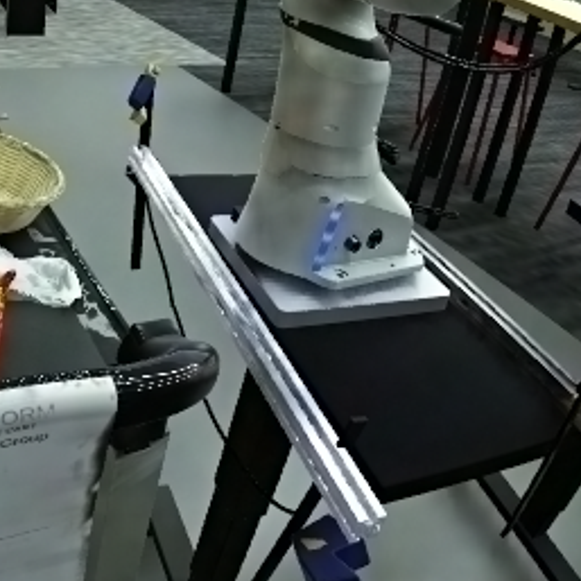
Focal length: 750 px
### Estimate the true distance between the spot at (387, 256) and the spot at (561, 521). In centimetres, please.
125 centimetres

### What depth does the camera see the spot at (561, 521) at, in centimetres?
175 centimetres

### From this vantage point, how far off is the spot at (206, 530), in centimetres?
111 centimetres

### Compare the spot at (200, 218) with the spot at (132, 557): which one is closer to the camera?
the spot at (132, 557)

### checking depth order, the spot at (387, 256) or the spot at (220, 444) nearer the camera?
the spot at (387, 256)

### How far from the camera would you say the spot at (231, 193) is, in centimetres?
100 centimetres

